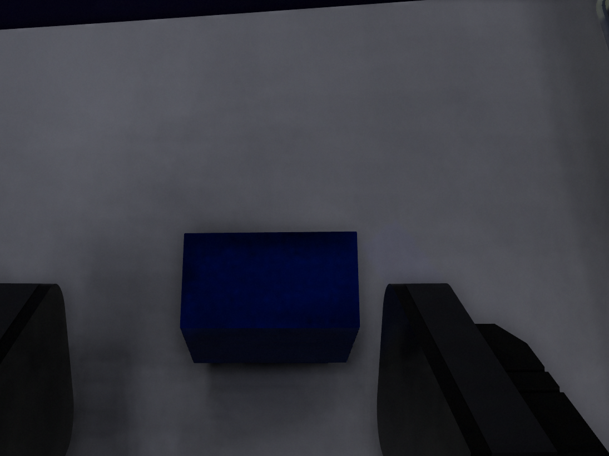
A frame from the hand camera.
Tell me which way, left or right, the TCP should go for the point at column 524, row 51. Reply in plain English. right
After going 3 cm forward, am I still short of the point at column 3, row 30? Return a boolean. true
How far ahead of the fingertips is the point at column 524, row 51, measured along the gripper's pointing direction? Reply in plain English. Estimated 5.6 cm.
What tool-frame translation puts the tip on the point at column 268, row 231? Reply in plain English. It needs 0.6 cm to the right, 0.6 cm up and 3.5 cm forward.
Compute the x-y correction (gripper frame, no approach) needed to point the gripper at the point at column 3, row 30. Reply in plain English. To line the gripper up with the point at column 3, row 30 in its own frame, it should move 4.0 cm to the left and 3.4 cm up.
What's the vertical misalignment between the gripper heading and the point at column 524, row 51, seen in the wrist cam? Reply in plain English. 3.1 cm up.
